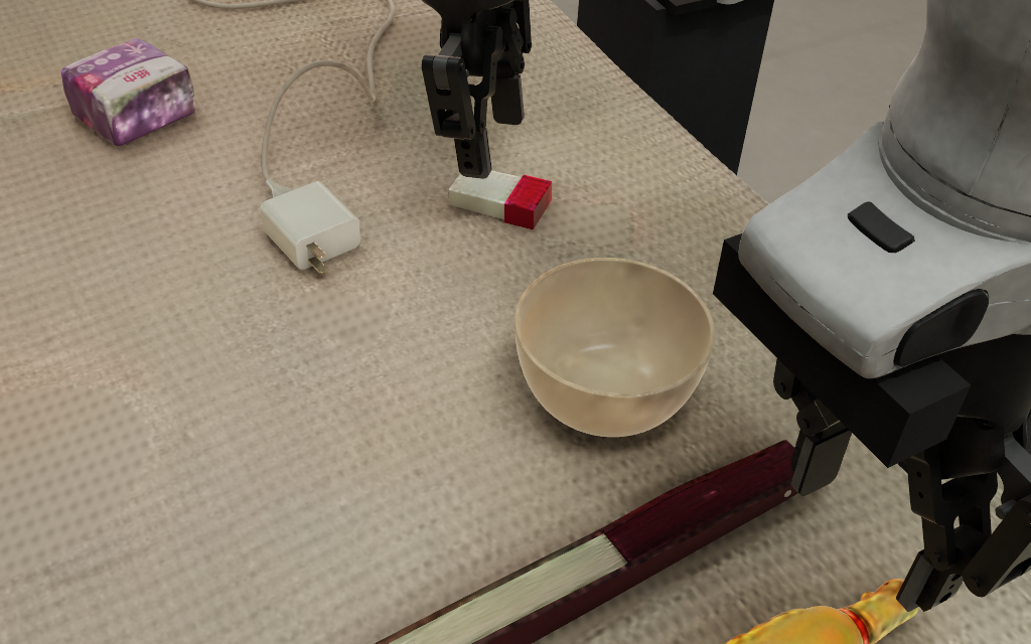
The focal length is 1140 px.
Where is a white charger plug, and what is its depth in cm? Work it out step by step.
Location: (328, 231)
Edge pixels: (282, 194), (338, 255)
Span in the image = √((338 − 282)² + (255 − 194)²) = 83 px
Physical span ≈ 5.8 cm
Distance from the camera = focal length × physical span ÷ span in the image = 1140 × 5.8 ÷ 83 = 79.7 cm
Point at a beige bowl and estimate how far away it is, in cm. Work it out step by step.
Location: (576, 332)
Edge pixels: (516, 347), (713, 347)
Span in the image = 713 − 516 = 197 px
Physical span ≈ 11.3 cm
Distance from the camera = focal length × physical span ÷ span in the image = 1140 × 11.3 ÷ 197 = 65.4 cm
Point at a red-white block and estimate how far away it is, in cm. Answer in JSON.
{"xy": [463, 189], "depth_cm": 82.5}
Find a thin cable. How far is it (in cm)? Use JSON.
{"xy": [285, 87], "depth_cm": 83.4}
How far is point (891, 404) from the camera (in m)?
0.340
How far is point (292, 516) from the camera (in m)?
0.630
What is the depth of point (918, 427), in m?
0.343
